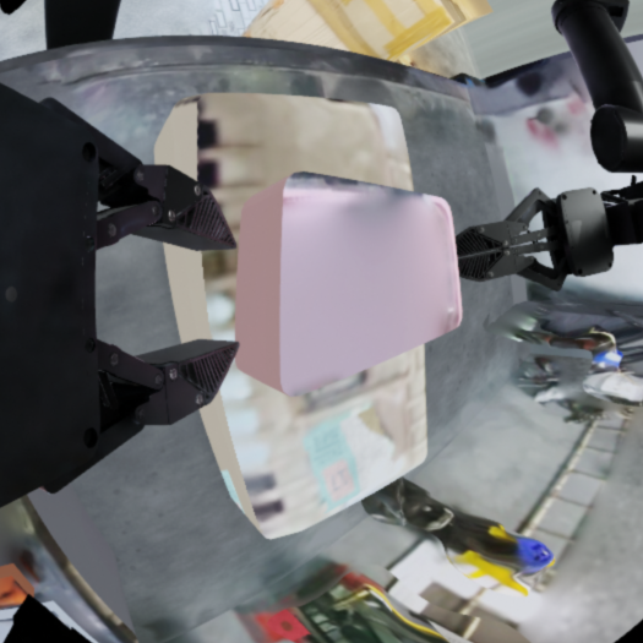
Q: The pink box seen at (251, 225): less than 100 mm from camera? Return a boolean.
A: false
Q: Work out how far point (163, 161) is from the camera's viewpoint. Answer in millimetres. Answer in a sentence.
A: The camera is 239 mm from point (163, 161).
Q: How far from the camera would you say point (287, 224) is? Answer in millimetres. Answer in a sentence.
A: I'd estimate 177 mm.
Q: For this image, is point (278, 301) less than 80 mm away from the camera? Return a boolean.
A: false
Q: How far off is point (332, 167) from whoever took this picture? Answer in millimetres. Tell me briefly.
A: Around 255 mm.
